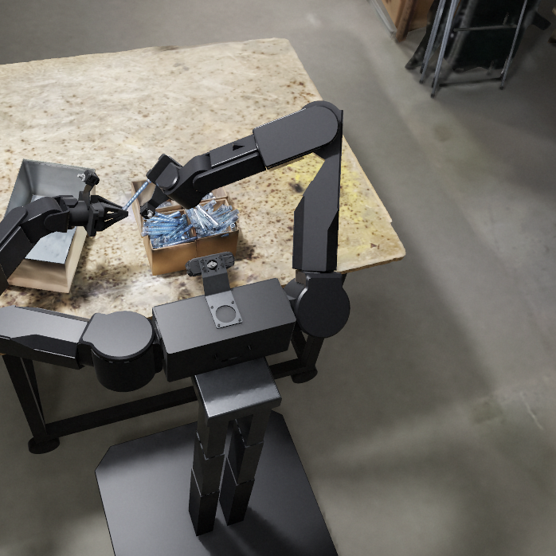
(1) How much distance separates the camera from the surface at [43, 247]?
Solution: 186 cm
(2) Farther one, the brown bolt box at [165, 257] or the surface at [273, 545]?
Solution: the surface at [273, 545]
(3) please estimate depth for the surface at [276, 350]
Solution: 149 cm
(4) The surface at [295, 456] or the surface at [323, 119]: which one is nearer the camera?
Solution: the surface at [323, 119]
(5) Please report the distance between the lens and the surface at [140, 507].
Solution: 211 cm
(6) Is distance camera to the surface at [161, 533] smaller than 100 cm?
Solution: no
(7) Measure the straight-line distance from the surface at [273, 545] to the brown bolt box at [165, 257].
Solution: 92 cm
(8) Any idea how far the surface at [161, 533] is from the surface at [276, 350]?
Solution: 89 cm
